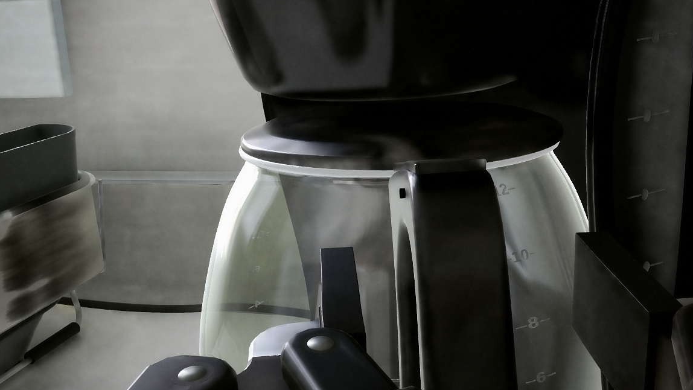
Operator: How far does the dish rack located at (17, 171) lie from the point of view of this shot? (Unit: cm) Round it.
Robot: 48 centimetres.
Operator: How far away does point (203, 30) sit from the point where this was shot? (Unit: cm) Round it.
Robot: 61 centimetres.
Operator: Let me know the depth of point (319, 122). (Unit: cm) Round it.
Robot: 28 centimetres.
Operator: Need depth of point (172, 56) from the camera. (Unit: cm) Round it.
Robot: 62 centimetres.
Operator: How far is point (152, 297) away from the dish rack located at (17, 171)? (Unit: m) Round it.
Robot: 0.20 metres.
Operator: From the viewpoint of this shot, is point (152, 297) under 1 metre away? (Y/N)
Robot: Y.
